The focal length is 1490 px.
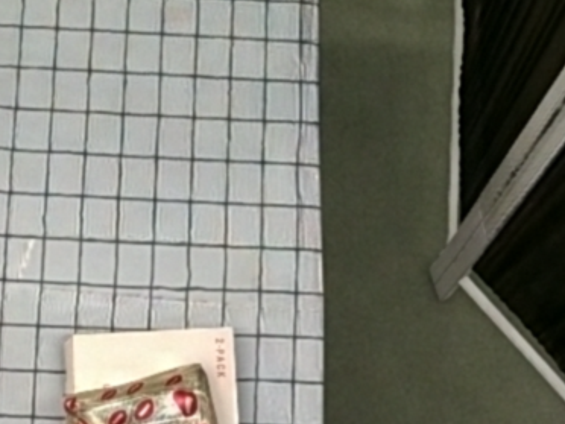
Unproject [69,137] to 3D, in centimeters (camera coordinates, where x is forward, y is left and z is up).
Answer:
(161.8, 23.1, 8.0)

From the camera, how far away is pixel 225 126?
163.4 cm

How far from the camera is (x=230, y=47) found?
5.444ft

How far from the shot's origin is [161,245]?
5.233 ft

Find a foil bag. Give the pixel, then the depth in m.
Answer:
[184,398], 1.477 m

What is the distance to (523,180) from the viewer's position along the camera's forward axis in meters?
1.74

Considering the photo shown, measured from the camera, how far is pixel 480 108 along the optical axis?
2.00 metres

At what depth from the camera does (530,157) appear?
1684 millimetres

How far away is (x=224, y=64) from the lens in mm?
1653

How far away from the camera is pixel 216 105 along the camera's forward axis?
5.381 ft
